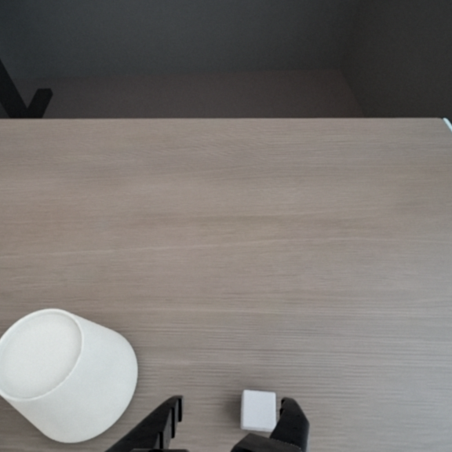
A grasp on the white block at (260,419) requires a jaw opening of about 20 mm.
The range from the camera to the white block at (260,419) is 192 mm.
